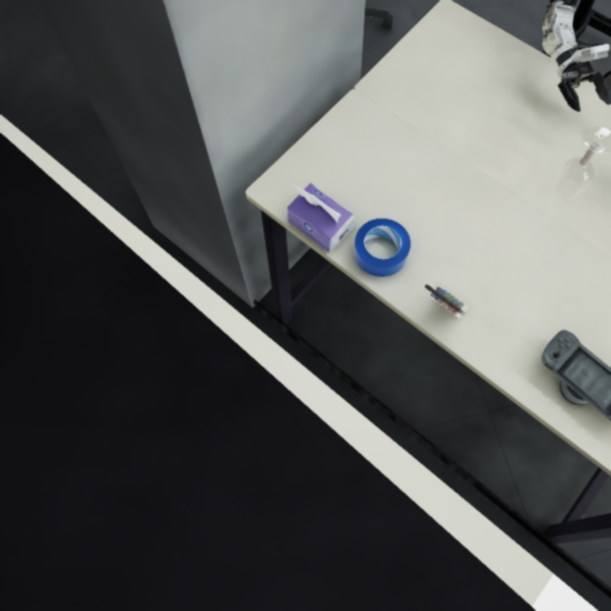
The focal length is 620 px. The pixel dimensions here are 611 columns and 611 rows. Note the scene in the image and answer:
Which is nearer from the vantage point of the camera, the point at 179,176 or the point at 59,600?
the point at 179,176

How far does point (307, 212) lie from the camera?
1338mm

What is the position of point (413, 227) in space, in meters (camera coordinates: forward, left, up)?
(1.392, -0.243, 0.175)

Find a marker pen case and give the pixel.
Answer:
[456,309]

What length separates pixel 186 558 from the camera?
185.5cm

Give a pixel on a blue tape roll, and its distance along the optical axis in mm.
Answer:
(375, 269), 1319 mm

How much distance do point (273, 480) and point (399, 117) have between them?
113.9 centimetres

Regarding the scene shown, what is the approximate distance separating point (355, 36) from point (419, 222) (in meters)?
0.538

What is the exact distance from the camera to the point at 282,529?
1.880 meters

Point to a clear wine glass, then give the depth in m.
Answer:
[574,184], 1.356 m

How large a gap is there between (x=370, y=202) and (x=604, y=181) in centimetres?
54.2

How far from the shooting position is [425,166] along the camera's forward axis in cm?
145.4

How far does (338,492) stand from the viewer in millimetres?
1919

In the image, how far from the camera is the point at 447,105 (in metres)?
1.522

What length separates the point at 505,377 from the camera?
1.255m

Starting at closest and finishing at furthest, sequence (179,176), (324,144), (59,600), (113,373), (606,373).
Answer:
(606,373), (324,144), (179,176), (59,600), (113,373)

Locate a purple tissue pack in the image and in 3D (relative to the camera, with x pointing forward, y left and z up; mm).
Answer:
[332,221], at (1328, -58, 181)

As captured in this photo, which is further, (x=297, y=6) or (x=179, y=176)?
(x=179, y=176)

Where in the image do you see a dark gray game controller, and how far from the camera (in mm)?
(591, 374), 1198 mm

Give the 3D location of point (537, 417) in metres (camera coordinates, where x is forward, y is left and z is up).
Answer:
(1.228, -0.460, -0.222)

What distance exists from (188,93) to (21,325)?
131.1 centimetres

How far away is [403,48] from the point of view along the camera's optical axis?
159.5 cm
